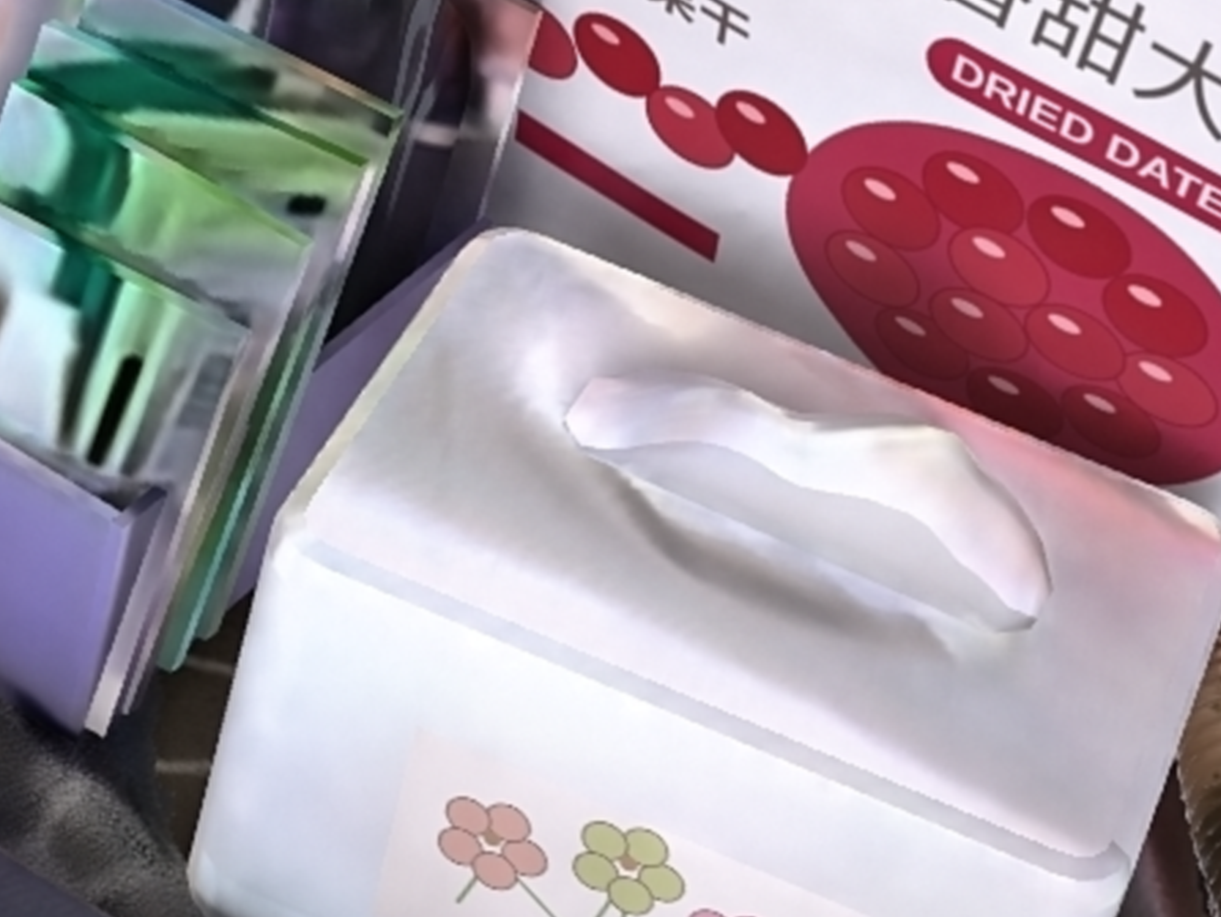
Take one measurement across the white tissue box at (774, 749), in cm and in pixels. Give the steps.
True span ~ 14.6 cm
Opposite edges: (268, 541), (1124, 893)
Apparent span = sqrt((1124 - 268)**2 + (893 - 541)**2) = 926 px
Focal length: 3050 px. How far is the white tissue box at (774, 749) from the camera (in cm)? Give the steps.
Depth = focal length * true span / apparent span = 3050 * 14.6 / 926 = 48.1 cm
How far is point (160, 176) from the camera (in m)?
0.533
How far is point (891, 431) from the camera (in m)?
0.513
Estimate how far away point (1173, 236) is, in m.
0.558
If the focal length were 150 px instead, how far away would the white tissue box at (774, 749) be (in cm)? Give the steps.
Depth = focal length * true span / apparent span = 150 * 14.6 / 926 = 2.4 cm
